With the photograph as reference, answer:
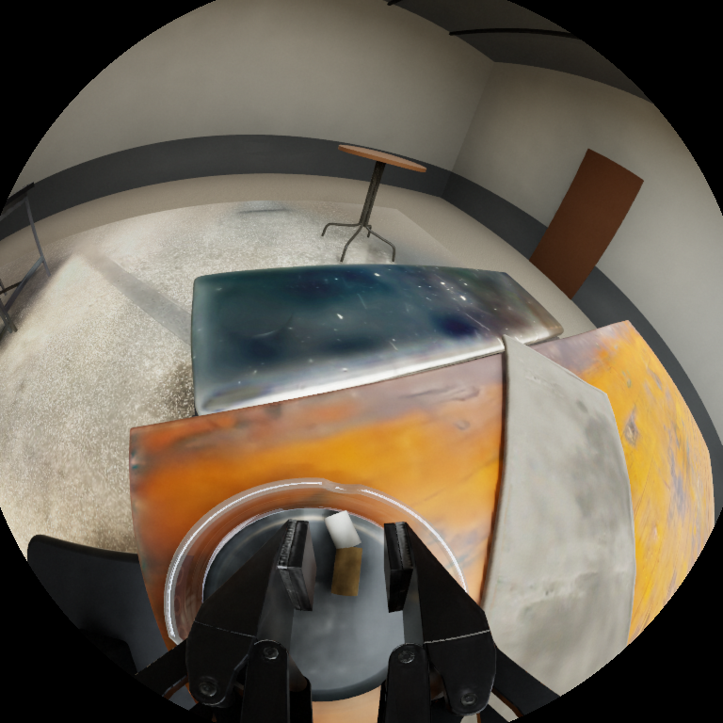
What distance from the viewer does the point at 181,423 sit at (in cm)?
11.4

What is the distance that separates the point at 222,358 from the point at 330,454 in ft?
1.230

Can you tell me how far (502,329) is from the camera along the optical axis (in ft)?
2.303

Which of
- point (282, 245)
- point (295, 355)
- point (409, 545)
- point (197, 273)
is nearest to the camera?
point (409, 545)

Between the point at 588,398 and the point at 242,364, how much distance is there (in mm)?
492

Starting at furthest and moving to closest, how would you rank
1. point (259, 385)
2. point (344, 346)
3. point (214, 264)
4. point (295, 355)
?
point (214, 264)
point (344, 346)
point (295, 355)
point (259, 385)

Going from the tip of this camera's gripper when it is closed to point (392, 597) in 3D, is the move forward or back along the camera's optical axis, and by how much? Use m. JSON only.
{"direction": "back", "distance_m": 0.018}

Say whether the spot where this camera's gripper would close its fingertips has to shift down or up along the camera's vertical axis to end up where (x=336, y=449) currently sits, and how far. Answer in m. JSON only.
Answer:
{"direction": "up", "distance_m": 0.019}

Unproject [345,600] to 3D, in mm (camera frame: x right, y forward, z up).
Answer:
(-7, 77, -95)

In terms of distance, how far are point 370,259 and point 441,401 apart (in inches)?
71.09

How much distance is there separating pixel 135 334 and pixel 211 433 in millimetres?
1276

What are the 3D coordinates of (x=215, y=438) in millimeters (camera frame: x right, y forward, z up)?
(-72, 116, -38)

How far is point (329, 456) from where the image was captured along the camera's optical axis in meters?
0.127

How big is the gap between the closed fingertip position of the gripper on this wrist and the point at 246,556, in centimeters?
4.5

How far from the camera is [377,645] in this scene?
0.212ft

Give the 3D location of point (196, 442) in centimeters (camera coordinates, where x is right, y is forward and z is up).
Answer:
(-8.1, 11.1, -4.0)

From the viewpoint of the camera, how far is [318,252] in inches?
67.27

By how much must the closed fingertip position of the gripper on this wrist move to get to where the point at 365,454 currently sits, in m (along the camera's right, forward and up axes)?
(0.006, 0.057, 0.015)

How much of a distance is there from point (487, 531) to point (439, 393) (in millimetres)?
92

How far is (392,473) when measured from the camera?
0.128 m

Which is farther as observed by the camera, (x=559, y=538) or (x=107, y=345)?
(x=107, y=345)

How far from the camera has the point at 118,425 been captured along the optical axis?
0.669 m

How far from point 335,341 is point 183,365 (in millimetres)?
777

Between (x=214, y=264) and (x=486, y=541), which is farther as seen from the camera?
(x=214, y=264)

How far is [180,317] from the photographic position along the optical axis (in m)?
1.061

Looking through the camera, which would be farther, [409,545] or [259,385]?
[259,385]

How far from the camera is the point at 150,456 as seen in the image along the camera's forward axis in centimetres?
9.8
